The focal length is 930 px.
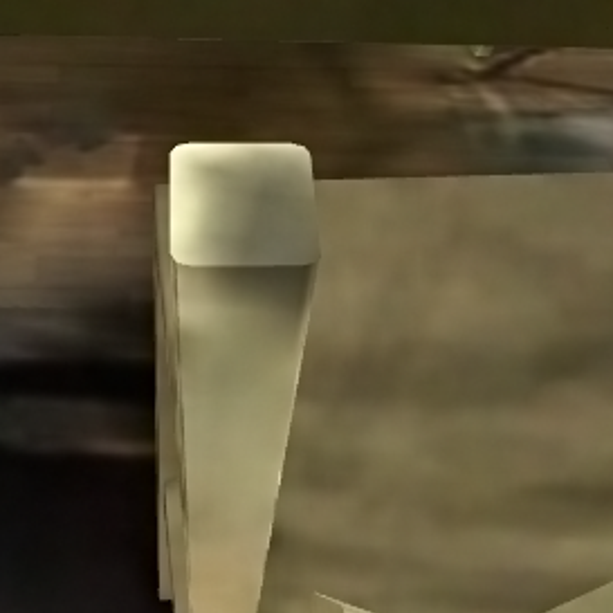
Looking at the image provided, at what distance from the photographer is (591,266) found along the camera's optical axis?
622mm

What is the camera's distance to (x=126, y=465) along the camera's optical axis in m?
1.179

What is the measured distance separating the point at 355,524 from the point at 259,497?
28.6 cm

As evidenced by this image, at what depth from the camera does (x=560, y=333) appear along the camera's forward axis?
1.905 ft

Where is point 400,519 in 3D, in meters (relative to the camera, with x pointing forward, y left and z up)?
(0.483, -0.045, -0.105)

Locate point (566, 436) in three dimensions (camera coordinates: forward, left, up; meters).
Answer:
(0.533, -0.136, -0.069)

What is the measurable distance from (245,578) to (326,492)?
23.6cm

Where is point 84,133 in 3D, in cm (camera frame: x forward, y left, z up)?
(159.0, 39.1, 30.5)

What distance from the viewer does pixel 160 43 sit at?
1801 millimetres

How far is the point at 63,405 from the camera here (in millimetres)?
1221

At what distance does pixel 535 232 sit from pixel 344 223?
4.89 inches

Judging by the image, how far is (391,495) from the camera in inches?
19.34

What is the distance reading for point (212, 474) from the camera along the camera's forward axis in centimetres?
18.8

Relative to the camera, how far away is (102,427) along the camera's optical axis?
1.209m

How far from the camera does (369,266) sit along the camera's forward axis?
59.3 centimetres
